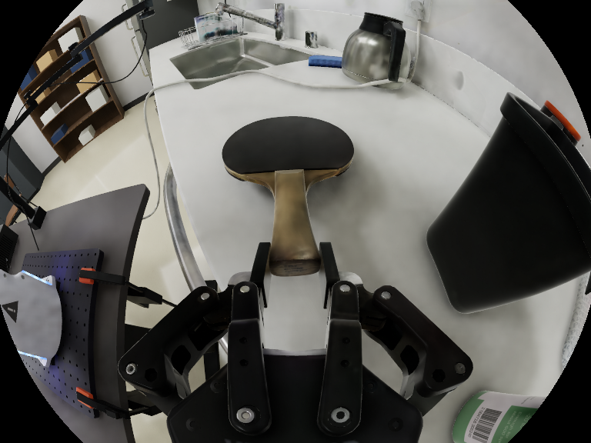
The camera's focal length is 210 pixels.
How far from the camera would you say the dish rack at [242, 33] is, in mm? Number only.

834

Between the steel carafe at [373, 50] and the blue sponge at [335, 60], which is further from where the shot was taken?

blue sponge

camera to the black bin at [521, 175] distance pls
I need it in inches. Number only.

2.7

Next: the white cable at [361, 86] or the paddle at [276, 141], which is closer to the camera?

paddle

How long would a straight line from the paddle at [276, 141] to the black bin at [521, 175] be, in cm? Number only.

23.1

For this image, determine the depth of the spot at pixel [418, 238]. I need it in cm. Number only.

19.9

